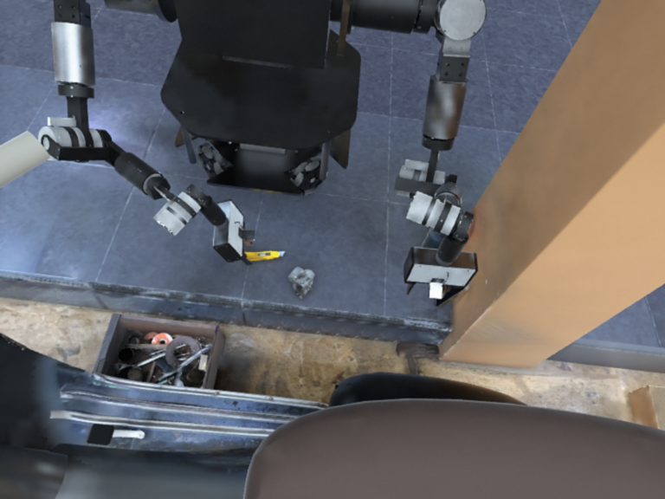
How far away does the open rectangular crate near (114, 329) sit from the point where this was shot?
a: 0.65m
b: 1.28m
b
Is the spot at pixel (41, 154) nearer the camera than the steel clutch plate near (184, 339), or is it the reverse?
a: the steel clutch plate near (184, 339)
b: the spot at pixel (41, 154)
b
Please verify whether the lens is less than 2.8m from the grey metal carburetor near (299, 282).
a: Yes
b: No
a
Does the spot at pixel (442, 305) or the spot at pixel (535, 35) sit farther from the camera?
a: the spot at pixel (535, 35)
b: the spot at pixel (442, 305)
a
Identify whichever of the spot at pixel (502, 120) and the spot at pixel (71, 103) lies farther from the camera.
a: the spot at pixel (502, 120)
b: the spot at pixel (71, 103)
a
Could you estimate how far the spot at pixel (175, 455) is from the camera?
a: 0.98m
b: 1.70m
a
how far away is the spot at pixel (347, 383) from the camera in this shot
a: 0.41m
b: 0.86m
b
